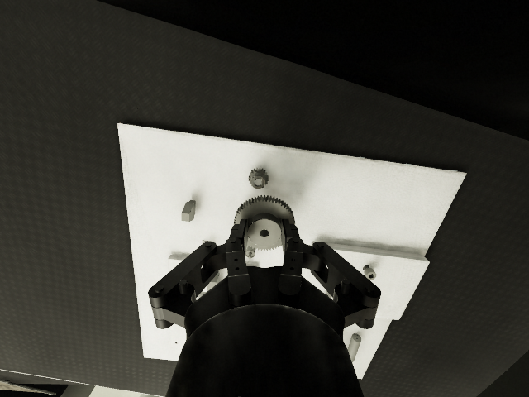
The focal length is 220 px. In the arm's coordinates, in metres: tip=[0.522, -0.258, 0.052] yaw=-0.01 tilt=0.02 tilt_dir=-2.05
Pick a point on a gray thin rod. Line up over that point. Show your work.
Gray thin rod: pixel (355, 346)
Where the gripper would land: (265, 205)
Error right in the picture ≈ 0.140 m
Error up in the picture ≈ -0.232 m
Picture right, in the arm's axes = (cos(yaw), sin(yaw)) = (cos(-0.01), sin(-0.01)) = (1.000, -0.010)
Picture up, in the arm's axes = (-sin(yaw), cos(yaw)) = (0.010, 1.000)
Move = error right × picture right + error up × picture up = 0.140 × (1.000, -0.010) + (-0.232) × (0.010, 1.000) = (0.138, -0.233) m
Target = tip + move = (0.522, -0.258) + (0.138, -0.233) = (0.660, -0.491) m
Length of the move = √(0.138² + (-0.233)²) = 0.271 m
Lined up before the move (within 0.02 m)? 0.271 ≥ 0.02, so no
